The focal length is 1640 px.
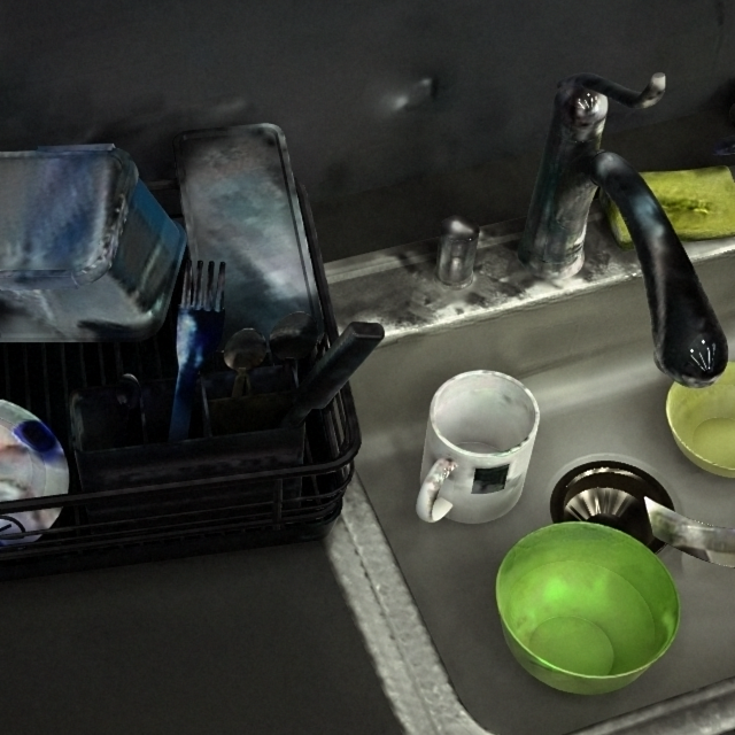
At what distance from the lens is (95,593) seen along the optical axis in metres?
1.144

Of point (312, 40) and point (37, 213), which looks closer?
point (37, 213)

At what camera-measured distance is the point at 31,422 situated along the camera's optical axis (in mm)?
1062

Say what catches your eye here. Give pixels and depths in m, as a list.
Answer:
- green dish [610,587]: 1.276 m
- white cup [493,447]: 1.382 m
- spoon [236,354]: 1.078 m
- black utensil [366,342]: 0.975 m
- blue fork [204,318]: 1.060 m

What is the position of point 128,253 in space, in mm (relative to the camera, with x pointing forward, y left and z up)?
(1081, 158, 75)

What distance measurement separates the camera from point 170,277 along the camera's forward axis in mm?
1132

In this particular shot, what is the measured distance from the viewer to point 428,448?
130.1 centimetres

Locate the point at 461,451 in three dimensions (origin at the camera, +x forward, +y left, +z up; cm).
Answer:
(126.3, -7.2, -6.5)

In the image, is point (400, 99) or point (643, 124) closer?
point (400, 99)

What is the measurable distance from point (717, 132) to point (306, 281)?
19.44 inches

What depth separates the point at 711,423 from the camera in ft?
4.660

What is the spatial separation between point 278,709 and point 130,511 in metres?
0.165

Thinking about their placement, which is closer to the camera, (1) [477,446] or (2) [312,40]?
(2) [312,40]

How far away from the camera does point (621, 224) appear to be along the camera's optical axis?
1.358m

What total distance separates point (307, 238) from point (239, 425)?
0.578ft

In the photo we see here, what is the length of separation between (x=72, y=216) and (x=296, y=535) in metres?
0.272

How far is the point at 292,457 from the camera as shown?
1084 mm

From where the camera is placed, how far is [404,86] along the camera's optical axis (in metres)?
1.330
